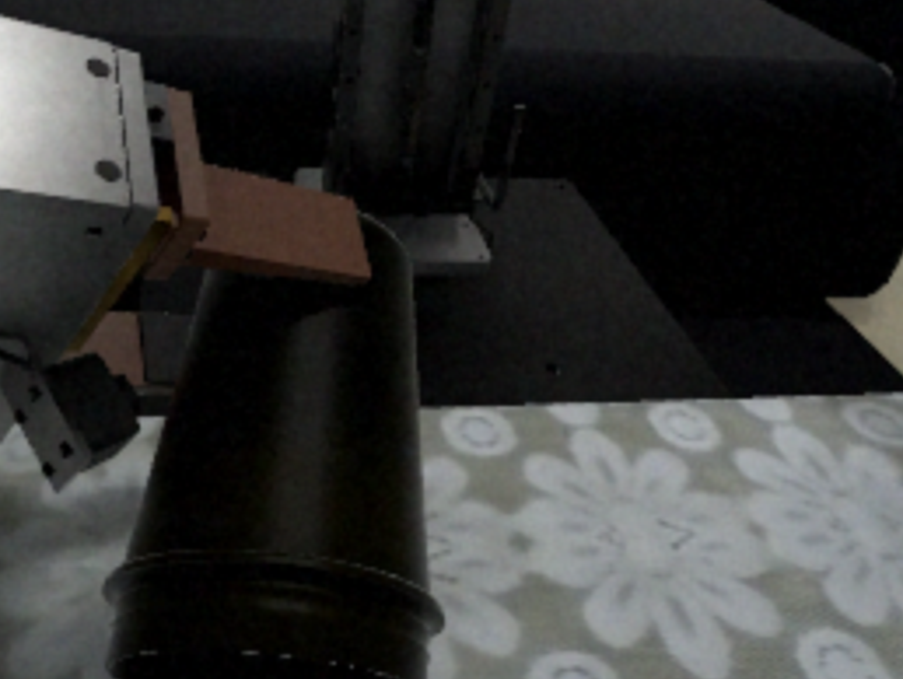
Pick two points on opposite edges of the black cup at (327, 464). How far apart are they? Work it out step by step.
Actual size ≈ 7.3 cm
Edges: (151, 472), (423, 460)
Size in the image = sqrt((423 - 151)^2 + (472 - 460)^2) = 272 px
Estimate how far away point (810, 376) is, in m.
1.340
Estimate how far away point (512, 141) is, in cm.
75.8
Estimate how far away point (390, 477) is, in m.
0.218
